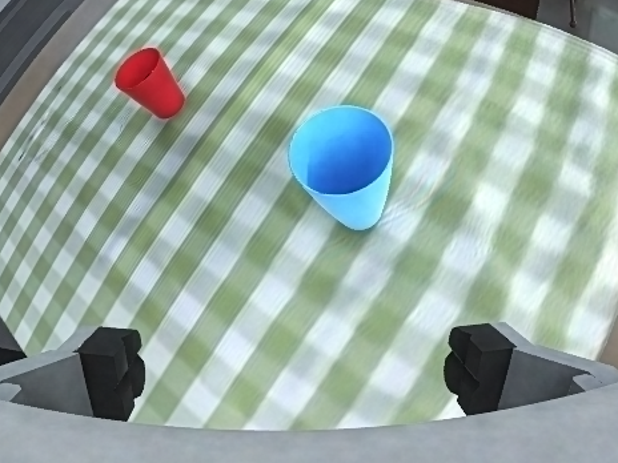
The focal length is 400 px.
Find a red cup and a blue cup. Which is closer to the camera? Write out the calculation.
Red cup: pixel (157, 99), depth ≈ 45.4 cm
Blue cup: pixel (333, 173), depth ≈ 35.0 cm
Compare the depths: 35.0 < 45.4
Closer to the camera: blue cup
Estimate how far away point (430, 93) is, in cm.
39.0
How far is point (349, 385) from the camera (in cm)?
32.2
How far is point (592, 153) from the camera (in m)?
0.310
